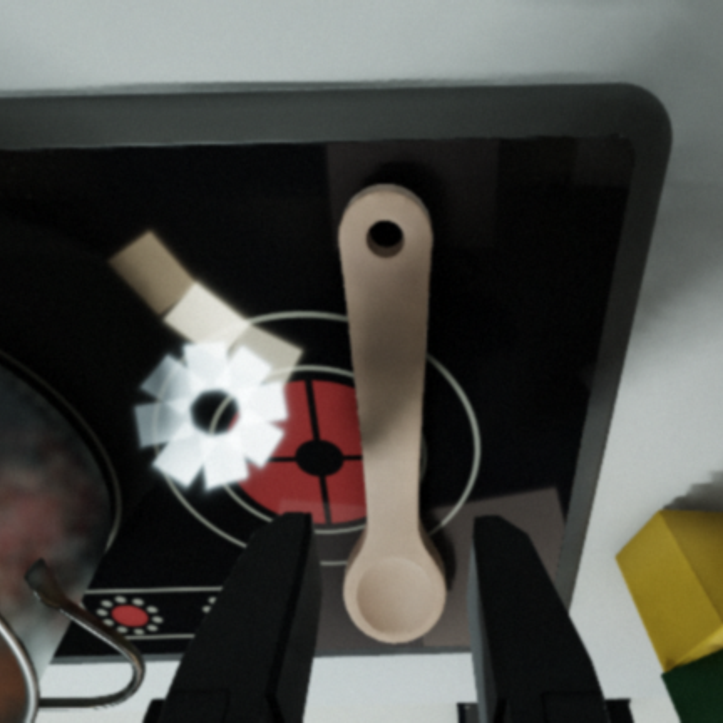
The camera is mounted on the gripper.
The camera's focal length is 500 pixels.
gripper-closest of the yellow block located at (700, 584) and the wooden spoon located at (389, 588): The wooden spoon.
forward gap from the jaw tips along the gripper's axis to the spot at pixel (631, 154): 3.8 cm.
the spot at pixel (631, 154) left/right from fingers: 4.9 cm right.
